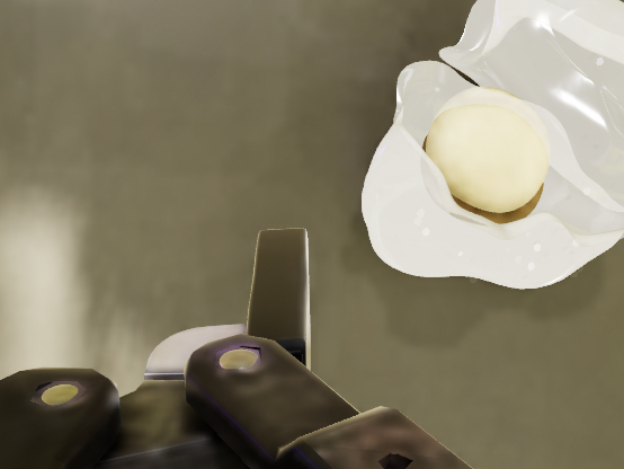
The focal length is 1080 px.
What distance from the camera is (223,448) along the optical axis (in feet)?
0.38

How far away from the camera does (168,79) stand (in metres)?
0.20

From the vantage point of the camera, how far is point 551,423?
0.23 m

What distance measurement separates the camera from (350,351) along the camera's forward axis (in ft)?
0.74

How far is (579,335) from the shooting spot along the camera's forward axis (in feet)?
0.73

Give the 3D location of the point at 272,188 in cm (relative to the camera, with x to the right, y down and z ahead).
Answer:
(-0.8, -0.9, 21.2)

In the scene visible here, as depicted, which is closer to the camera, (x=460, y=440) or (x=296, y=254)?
(x=296, y=254)

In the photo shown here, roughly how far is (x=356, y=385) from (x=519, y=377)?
1.37 inches

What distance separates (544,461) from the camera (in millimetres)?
236

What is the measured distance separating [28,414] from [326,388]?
0.03 metres

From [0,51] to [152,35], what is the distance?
0.094 feet

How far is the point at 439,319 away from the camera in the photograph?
0.22 meters

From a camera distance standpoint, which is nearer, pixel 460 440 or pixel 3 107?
pixel 3 107

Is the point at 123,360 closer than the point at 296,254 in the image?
No

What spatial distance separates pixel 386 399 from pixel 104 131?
0.08 metres

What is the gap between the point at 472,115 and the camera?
0.20 meters

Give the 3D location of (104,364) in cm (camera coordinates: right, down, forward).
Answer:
(-4.3, 2.7, 22.8)

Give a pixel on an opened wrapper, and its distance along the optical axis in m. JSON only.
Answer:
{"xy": [617, 58], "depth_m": 0.185}
